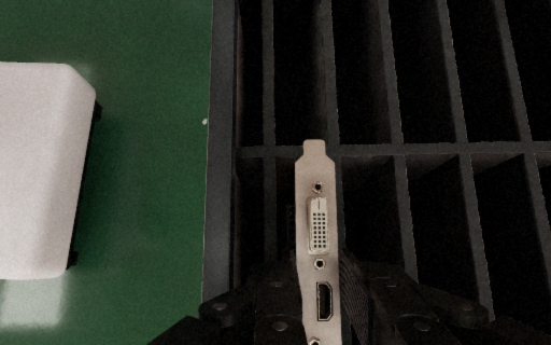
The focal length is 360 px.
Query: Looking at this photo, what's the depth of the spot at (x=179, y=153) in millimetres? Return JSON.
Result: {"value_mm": 1113}
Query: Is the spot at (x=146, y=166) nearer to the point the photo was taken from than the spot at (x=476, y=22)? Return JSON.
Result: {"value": false}
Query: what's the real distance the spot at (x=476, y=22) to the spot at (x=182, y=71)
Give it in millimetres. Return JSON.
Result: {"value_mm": 1053}
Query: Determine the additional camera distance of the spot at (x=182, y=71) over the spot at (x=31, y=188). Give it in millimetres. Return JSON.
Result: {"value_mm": 358}
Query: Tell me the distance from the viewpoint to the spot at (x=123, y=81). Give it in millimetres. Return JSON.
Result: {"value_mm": 1172}
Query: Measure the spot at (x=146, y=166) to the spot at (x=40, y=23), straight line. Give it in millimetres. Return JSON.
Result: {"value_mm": 652}
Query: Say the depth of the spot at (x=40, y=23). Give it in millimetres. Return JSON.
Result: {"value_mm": 1223}
